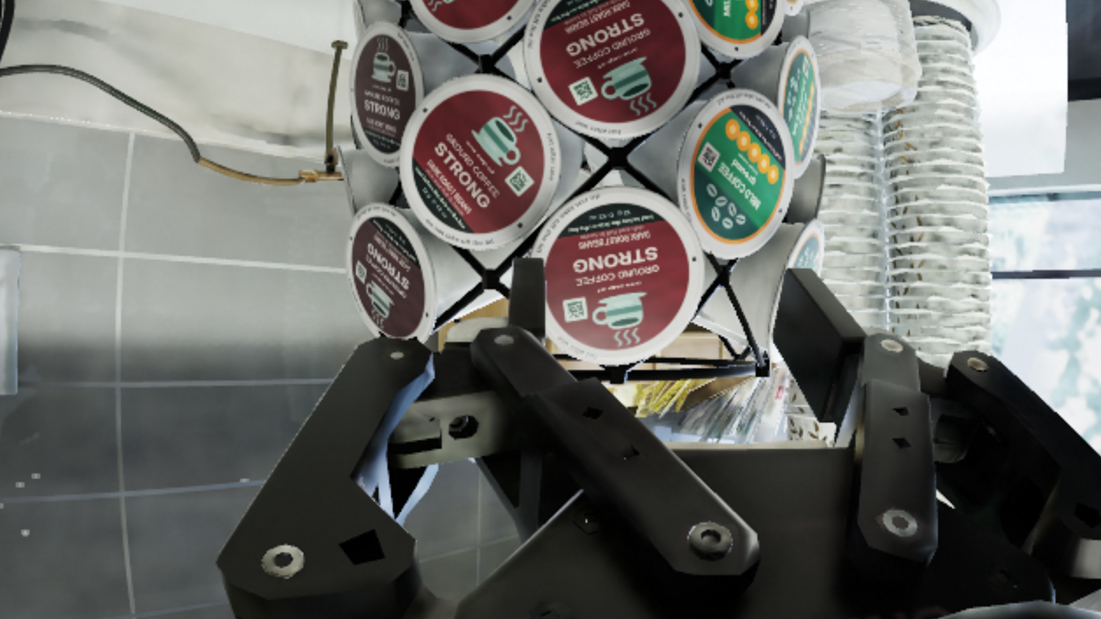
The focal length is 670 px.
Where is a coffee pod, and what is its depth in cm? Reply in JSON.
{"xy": [630, 276], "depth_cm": 18.0}
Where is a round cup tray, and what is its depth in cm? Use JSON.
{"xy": [975, 14], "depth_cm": 37.2}
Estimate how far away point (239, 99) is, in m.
0.543
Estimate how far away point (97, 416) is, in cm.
46.9
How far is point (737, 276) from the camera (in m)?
0.205
